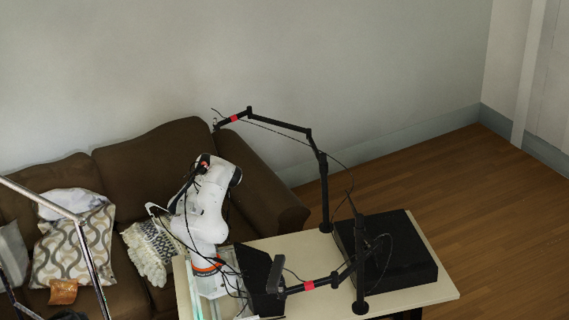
[INFO] which nearer the clothes rack at (84, 245) or the orange bag at (64, 289): clothes rack
[INFO] the surface at (237, 124) vs the surface at (78, 155) nearer: surface at (78, 155)
[INFO] the clothes rack at (84, 245) → the orange bag at (64, 289) length (meters): 1.4
